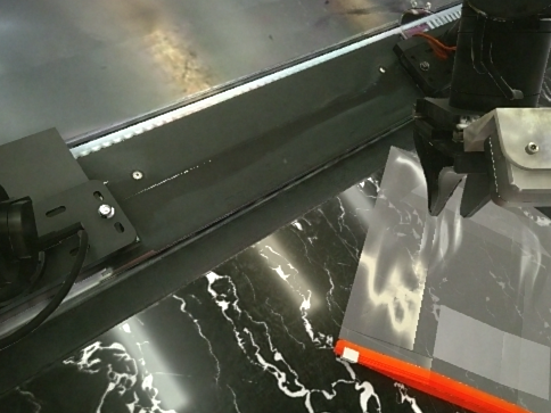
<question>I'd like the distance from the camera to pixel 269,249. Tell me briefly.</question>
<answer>Somewhere near 426 mm.</answer>
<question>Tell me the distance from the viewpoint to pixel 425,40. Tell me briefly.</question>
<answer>Roughly 596 mm from the viewpoint.</answer>
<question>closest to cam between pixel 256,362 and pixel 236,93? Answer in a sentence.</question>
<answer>Pretty sure it's pixel 256,362.</answer>
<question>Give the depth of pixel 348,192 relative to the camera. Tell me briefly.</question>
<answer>478 mm or so.</answer>
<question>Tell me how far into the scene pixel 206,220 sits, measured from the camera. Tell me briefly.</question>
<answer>Around 420 mm.</answer>
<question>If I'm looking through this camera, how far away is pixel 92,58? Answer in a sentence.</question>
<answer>The camera is 467 mm from pixel 92,58.</answer>
